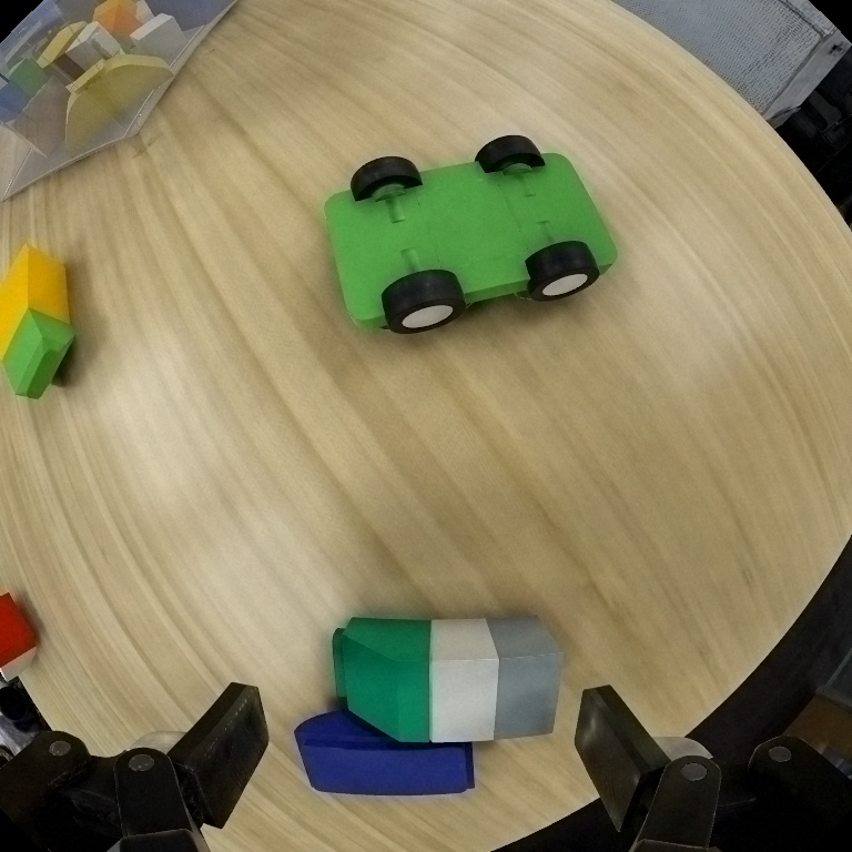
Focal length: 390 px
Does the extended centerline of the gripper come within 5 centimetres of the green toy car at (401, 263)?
No.

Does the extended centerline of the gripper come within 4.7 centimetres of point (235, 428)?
No.

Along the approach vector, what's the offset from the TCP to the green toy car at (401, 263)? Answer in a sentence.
Along the tool axis, the green toy car at (401, 263) sits beyond the tool tip by 1 centimetre.

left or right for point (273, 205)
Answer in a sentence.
The lateral correction needed for point (273, 205) is to the left.

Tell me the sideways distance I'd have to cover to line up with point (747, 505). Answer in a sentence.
I need to move sideways to line up with point (747, 505), and the move is 14 centimetres to the right.

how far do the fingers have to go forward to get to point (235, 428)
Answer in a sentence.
Along the tool axis, point (235, 428) sits beyond the tool tip by 4 centimetres.

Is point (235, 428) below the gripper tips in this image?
No.

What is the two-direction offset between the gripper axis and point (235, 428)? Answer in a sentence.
In the end effector's frame, pointing the fingers straight at point (235, 428) calls for a shift of 7 centimetres to the left and 8 centimetres up.

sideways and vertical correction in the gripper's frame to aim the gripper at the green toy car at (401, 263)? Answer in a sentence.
The alignment correction needed for the green toy car at (401, 263) in the gripper's frame is 1 centimetre to the left and 13 centimetres up.

